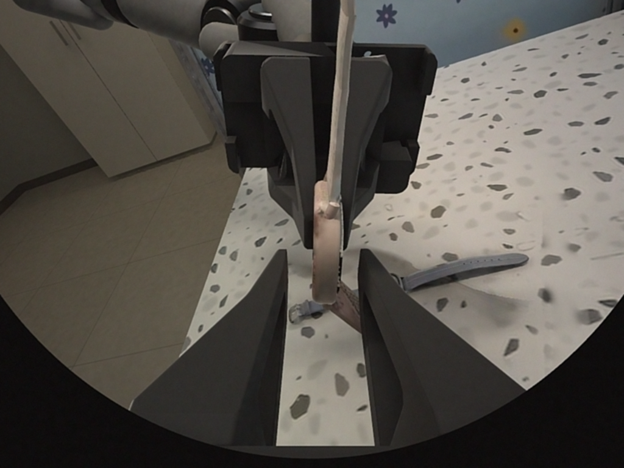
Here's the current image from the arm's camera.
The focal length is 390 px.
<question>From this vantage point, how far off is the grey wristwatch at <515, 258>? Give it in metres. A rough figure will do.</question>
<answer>0.34 m.</answer>
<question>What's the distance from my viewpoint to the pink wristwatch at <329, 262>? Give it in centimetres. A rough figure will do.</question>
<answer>10 cm.</answer>
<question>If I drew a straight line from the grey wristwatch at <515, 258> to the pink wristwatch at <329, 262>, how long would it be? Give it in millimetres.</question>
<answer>297 mm.</answer>
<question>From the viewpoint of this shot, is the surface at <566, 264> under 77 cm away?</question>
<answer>Yes.</answer>
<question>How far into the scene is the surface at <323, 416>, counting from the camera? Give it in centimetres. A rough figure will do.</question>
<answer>30 cm.</answer>
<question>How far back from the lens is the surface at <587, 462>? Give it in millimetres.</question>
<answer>16 mm.</answer>
